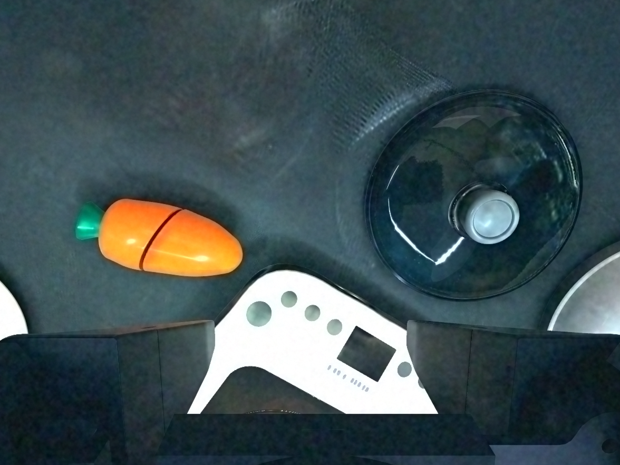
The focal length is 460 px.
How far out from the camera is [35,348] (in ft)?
0.325

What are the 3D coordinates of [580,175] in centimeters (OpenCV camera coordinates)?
(14.1, -3.0, 24.5)

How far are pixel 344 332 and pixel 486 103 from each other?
0.442ft

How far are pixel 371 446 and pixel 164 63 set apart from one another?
208 millimetres

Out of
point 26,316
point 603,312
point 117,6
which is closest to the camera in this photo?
point 117,6

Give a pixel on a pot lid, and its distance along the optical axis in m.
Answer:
(515, 174), 0.233 m

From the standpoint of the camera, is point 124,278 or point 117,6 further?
point 124,278

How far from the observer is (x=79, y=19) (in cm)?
21.5

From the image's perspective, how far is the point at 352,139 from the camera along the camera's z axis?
239mm

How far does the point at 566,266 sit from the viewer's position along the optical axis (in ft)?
0.884

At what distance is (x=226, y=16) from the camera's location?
21.7 centimetres

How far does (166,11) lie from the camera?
0.707ft

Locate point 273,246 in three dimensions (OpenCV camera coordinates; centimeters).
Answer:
(-2.0, 0.8, 25.7)

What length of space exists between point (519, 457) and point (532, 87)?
0.202 meters

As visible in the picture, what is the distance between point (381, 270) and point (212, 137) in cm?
11.8

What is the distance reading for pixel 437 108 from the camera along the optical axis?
23.0 cm

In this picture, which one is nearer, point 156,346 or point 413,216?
point 156,346

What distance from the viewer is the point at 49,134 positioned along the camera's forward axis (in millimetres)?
231
